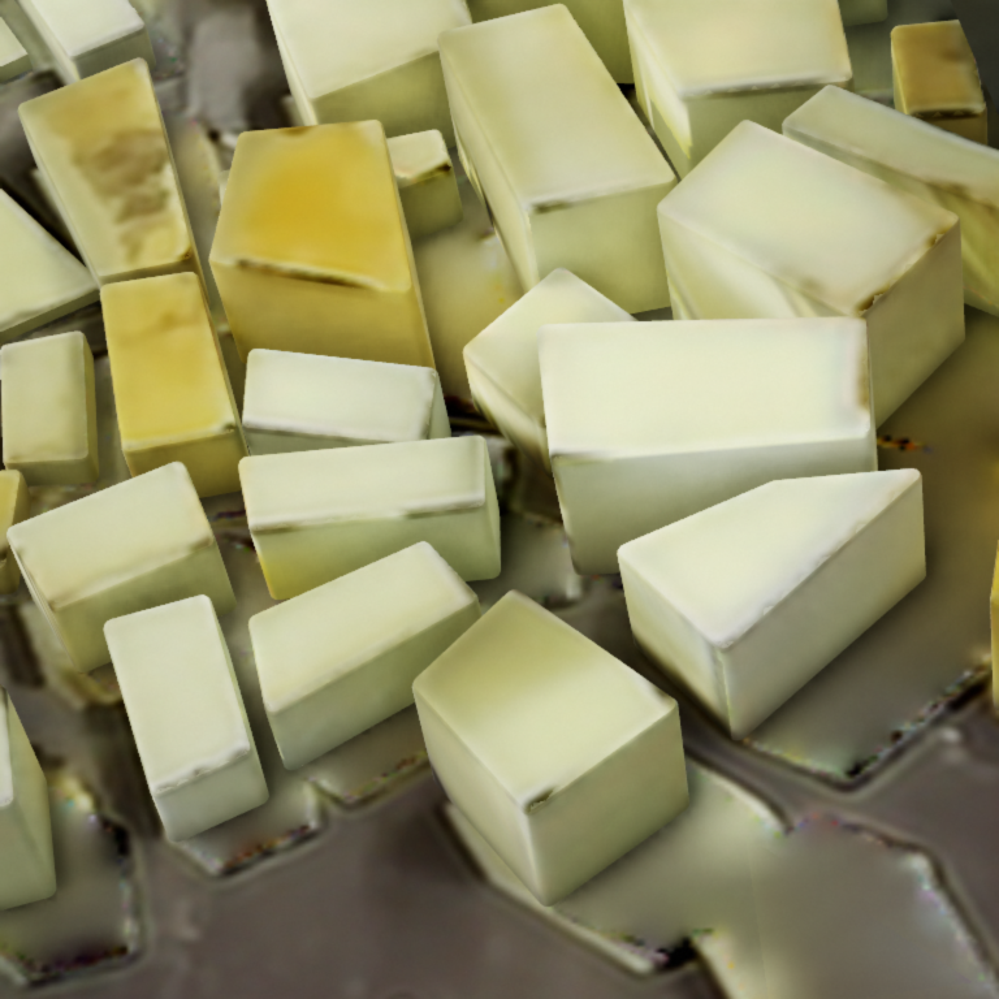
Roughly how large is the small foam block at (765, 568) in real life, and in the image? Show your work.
Actual size ≈ 4.7 cm
Opposite edges: (656, 665), (876, 471)
Size in the image = √((876 − 656)² + (665 − 471)²) = 293 px
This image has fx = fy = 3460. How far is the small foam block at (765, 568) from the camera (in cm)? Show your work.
Distance from the camera = focal length × actual size / size in the image = 3460 × 4.7 / 293 = 55.5 cm
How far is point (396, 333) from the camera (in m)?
0.571
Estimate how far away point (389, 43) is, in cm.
59.8
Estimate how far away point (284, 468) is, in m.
0.553
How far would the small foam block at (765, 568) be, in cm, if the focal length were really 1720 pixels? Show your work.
Distance from the camera = focal length × actual size / size in the image = 1720 × 4.7 / 293 = 27.6 cm
